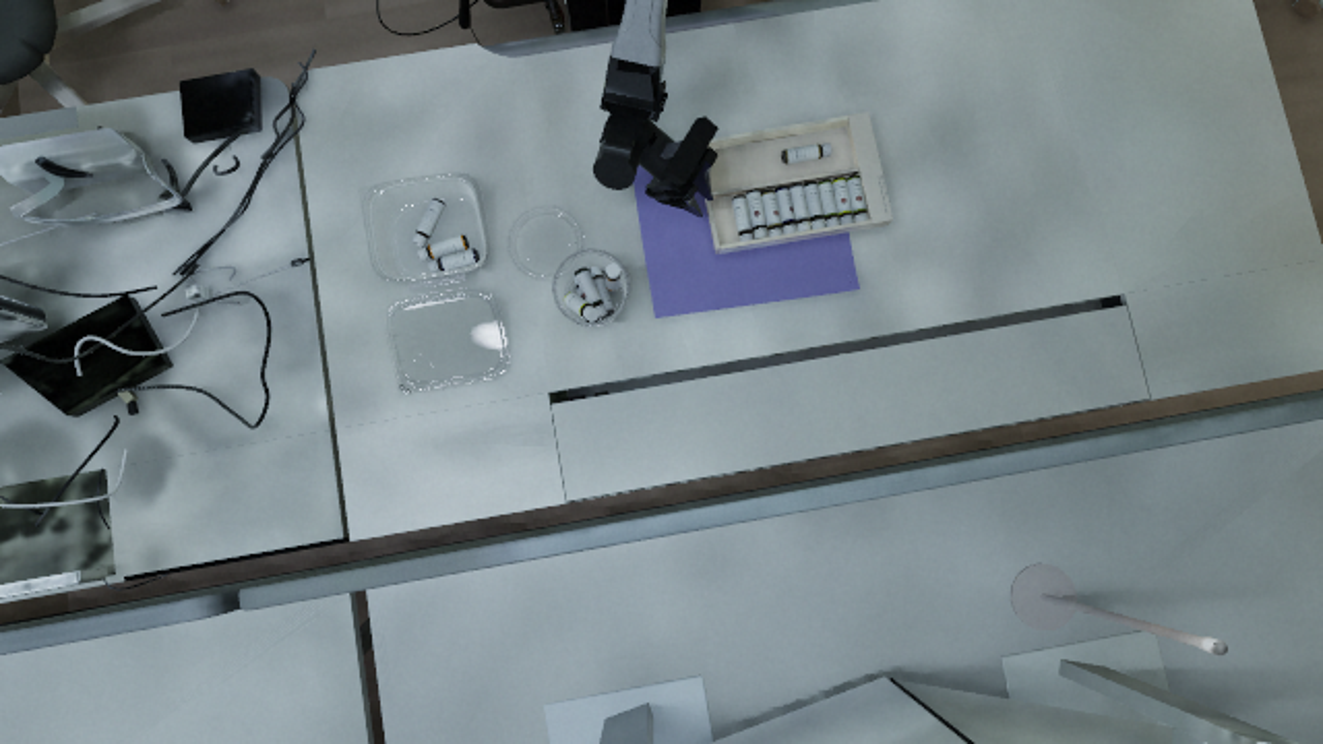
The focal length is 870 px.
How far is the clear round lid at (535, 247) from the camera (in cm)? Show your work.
True size: about 12.5 cm
Opposite edges: (515, 268), (571, 212)
Size in the image = sqrt((571 - 515)^2 + (268 - 212)^2) = 79 px
Depth = focal length * true size / size in the image = 870 * 12.5 / 79 = 137.7 cm
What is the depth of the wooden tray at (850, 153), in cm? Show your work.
True size: about 18.9 cm
Opposite edges: (784, 126), (803, 239)
Size in the image = sqrt((803 - 784)^2 + (239 - 126)^2) = 115 px
Depth = focal length * true size / size in the image = 870 * 18.9 / 115 = 143.0 cm
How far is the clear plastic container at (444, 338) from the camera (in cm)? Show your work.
True size: about 18.1 cm
Opposite edges: (388, 348), (506, 328)
Size in the image = sqrt((506 - 388)^2 + (348 - 328)^2) = 120 px
Depth = focal length * true size / size in the image = 870 * 18.1 / 120 = 131.2 cm
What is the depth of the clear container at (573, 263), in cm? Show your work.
True size: about 12.4 cm
Opposite edges: (564, 260), (618, 314)
Size in the image = sqrt((618 - 564)^2 + (314 - 260)^2) = 76 px
Depth = focal length * true size / size in the image = 870 * 12.4 / 76 = 141.9 cm
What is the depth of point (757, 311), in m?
1.382
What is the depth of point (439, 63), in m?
1.432
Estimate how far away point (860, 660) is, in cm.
131.1
